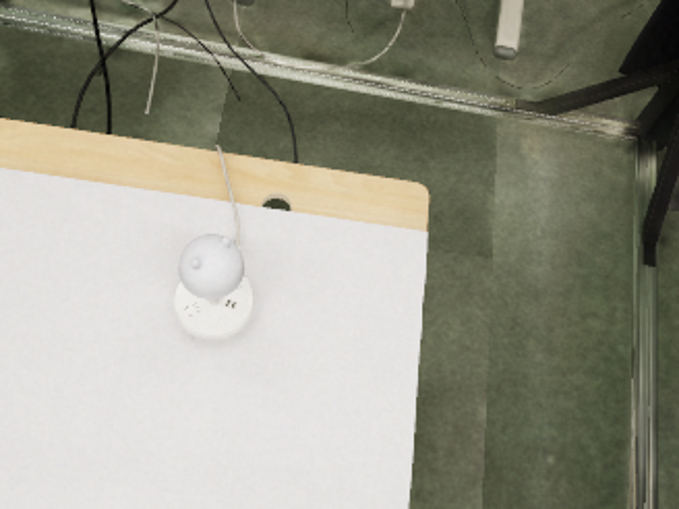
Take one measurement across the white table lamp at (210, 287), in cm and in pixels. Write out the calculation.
Real span ≈ 11.2 cm
Edges: (175, 287), (252, 287)
Span in pixels = 252 - 175 = 77 px
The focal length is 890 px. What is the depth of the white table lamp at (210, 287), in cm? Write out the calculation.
Depth = focal length * real span / span in pixels = 890 * 11.2 / 77 = 129.5 cm
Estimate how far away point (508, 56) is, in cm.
241.3
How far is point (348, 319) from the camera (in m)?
1.380
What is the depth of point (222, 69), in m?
2.203
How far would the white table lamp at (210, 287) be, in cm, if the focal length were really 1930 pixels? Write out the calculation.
Depth = focal length * real span / span in pixels = 1930 * 11.2 / 77 = 280.7 cm
